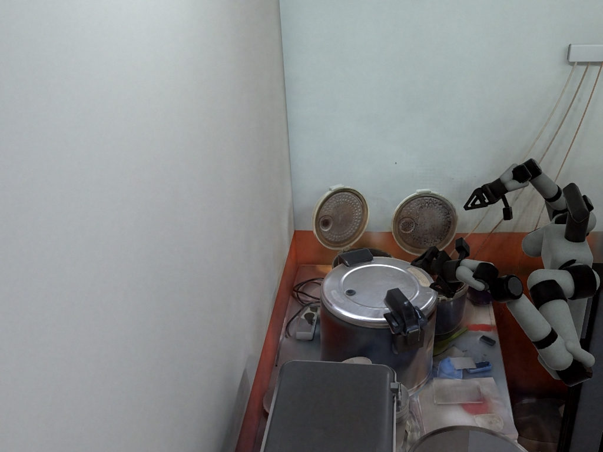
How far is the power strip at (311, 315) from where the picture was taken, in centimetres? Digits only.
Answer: 260
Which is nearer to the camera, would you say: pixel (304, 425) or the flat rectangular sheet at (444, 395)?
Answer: pixel (304, 425)
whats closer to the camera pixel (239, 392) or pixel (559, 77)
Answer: pixel (239, 392)
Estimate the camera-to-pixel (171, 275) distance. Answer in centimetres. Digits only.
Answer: 130
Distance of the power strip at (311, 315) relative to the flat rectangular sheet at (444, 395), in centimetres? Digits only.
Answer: 62
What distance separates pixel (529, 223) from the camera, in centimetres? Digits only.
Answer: 274
